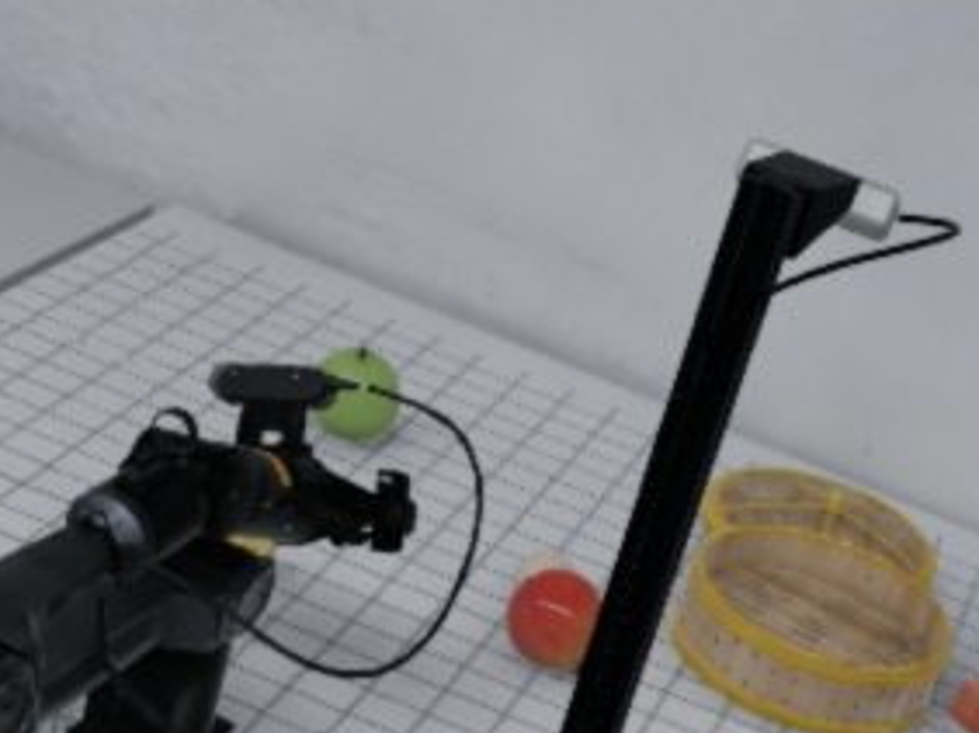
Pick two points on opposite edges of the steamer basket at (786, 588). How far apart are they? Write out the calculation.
Real span ≈ 21.3 cm
Opposite edges: (683, 587), (937, 678)
Span in the image = √((937 - 683)² + (678 - 587)²) = 270 px
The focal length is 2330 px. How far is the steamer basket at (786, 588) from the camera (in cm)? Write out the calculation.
Distance from the camera = focal length × real span / span in the image = 2330 × 21.3 / 270 = 183.8 cm
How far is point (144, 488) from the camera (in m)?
1.37
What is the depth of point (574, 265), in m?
2.26
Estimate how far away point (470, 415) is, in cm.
214.3
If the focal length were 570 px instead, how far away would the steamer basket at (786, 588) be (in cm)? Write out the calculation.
Distance from the camera = focal length × real span / span in the image = 570 × 21.3 / 270 = 45.0 cm
